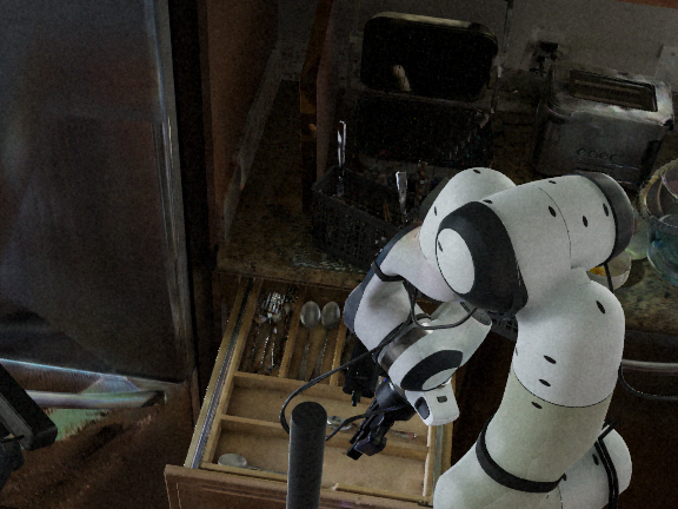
### Looking at this photo, would you say the silver toaster at (580, 103) is nearer to the camera than the spot at pixel (102, 233)? Yes or no?
no

### the depth at the dark grey cutlery basket at (330, 249)? Round it.
6 ft

### What is the Euclidean distance between the long brown slab at (324, 38) and the spot at pixel (186, 344)? Round it.
2 ft

### how far is the dark grey cutlery basket at (330, 249) from the spot at pixel (75, 465) in real life
Round it.
3 ft

### depth from camera for the long brown slab at (324, 38)
Round it.
5 ft

### I'd like the distance from the camera to the spot at pixel (75, 465). Round it.
7 ft

### Quick one: depth of the black open contact grill at (463, 138)? Round it.
6 ft

### Out of the spot at pixel (186, 344) and the spot at pixel (115, 160), which is closer in?
the spot at pixel (115, 160)

